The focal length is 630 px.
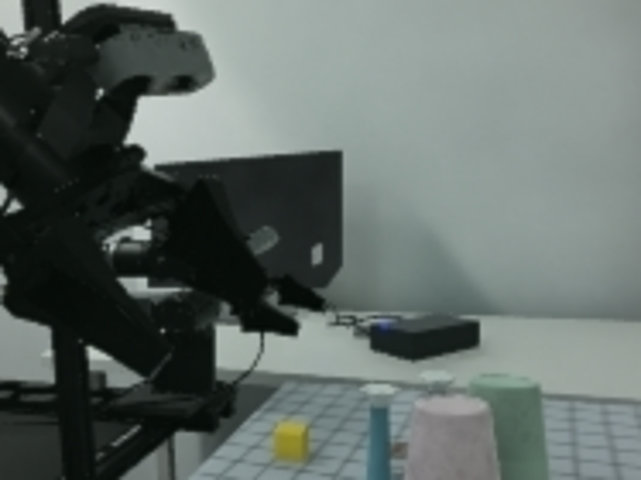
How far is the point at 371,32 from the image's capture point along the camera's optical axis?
1.697 metres

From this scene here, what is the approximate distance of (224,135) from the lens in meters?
1.826

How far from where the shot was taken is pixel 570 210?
5.217 feet

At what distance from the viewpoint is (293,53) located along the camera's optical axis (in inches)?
69.17

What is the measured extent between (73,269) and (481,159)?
4.841ft

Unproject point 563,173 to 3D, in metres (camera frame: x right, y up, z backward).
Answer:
(0.524, 0.135, -1.591)

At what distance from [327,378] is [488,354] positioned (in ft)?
1.103

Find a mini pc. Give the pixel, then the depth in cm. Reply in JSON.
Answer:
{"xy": [409, 337], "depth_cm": 122.0}

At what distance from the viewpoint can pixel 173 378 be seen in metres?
0.906

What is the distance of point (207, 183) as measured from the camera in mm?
361

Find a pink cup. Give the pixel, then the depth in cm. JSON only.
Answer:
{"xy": [464, 468], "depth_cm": 47.1}

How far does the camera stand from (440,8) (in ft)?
5.411

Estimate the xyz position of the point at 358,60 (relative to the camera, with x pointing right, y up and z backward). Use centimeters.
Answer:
(6.6, 43.9, -171.0)

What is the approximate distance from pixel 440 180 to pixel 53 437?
3.721ft

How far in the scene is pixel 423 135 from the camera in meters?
1.674
